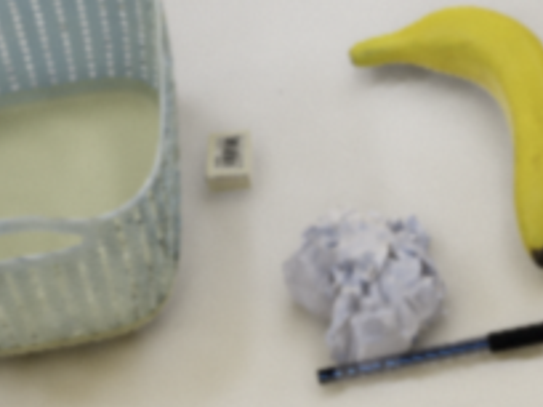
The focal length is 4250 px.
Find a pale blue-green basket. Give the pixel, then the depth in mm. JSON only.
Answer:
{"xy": [99, 171], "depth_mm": 2164}

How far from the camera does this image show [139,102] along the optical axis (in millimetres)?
2196

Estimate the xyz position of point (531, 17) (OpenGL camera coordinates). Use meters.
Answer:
(0.134, 0.096, -2.189)

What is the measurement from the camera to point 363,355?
202.7 centimetres

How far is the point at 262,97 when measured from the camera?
2.185 meters

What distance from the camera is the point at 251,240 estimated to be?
2.112 metres

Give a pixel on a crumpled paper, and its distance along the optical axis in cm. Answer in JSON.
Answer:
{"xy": [360, 267], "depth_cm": 202.9}

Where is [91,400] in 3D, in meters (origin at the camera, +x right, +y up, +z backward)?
(-0.086, -0.095, -2.055)

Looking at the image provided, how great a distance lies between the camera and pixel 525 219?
80.54 inches

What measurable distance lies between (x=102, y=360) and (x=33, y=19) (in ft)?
0.687

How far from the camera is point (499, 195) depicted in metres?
2.102

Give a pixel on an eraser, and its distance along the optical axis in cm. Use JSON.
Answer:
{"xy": [222, 176], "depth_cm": 213.3}

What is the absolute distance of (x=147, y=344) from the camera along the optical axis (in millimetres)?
2075

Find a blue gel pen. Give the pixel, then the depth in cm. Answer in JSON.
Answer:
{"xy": [509, 336], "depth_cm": 201.9}

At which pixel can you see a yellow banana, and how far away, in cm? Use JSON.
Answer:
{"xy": [451, 46], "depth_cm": 214.3}

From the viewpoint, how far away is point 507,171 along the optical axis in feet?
6.931
